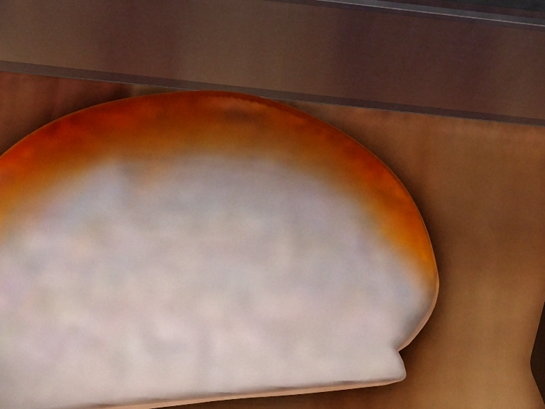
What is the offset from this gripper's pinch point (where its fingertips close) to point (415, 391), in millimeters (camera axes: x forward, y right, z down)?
(15, 25, 12)

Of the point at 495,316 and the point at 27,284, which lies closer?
the point at 27,284

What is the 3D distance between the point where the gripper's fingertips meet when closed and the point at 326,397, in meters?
0.023

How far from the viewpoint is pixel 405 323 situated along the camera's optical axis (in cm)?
8.1

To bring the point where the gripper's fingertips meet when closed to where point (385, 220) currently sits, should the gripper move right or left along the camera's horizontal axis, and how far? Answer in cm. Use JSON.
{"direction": "right", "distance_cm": 1.9}

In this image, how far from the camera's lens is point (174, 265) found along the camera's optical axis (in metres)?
0.082

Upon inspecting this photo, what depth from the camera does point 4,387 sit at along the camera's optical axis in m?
0.078

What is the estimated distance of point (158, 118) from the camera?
86 millimetres

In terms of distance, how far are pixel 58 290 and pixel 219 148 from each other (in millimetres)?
24

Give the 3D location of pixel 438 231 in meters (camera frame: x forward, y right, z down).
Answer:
(0.104, 0.024, 0.004)

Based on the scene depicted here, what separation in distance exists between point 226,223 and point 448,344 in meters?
0.038

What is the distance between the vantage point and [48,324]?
0.080m

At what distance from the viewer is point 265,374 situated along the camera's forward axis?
0.079 meters

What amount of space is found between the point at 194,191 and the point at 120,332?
0.018 meters

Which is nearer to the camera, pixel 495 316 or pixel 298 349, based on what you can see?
pixel 298 349

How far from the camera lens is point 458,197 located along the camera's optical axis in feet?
0.347

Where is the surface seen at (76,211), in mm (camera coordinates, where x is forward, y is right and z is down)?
(83, -22, 1)

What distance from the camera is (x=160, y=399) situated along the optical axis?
0.079m

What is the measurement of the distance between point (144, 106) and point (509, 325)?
0.058 m

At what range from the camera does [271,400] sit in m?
0.098

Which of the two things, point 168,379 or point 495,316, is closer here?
point 168,379

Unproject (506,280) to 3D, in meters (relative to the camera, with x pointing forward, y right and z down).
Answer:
(0.103, 0.033, 0.011)
